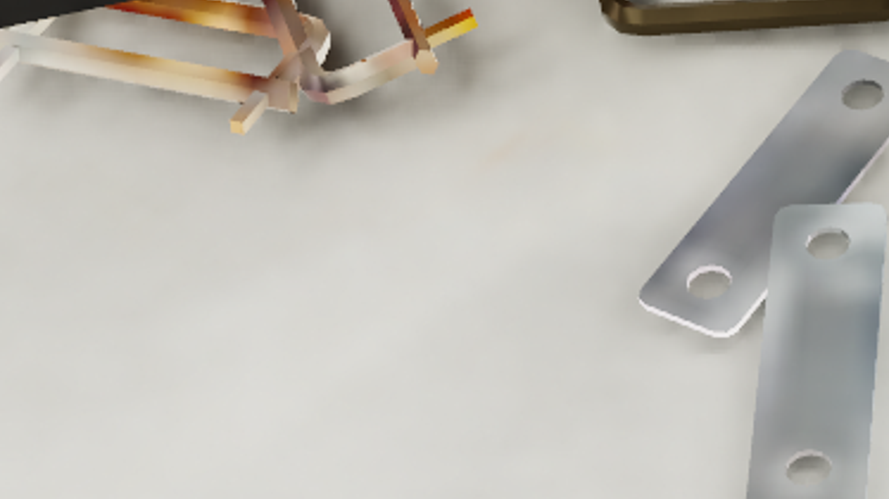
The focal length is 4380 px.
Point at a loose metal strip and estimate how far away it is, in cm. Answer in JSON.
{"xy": [833, 414], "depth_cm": 38.8}
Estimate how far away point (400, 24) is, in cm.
42.6
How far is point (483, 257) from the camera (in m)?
0.410
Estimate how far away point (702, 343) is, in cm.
39.8
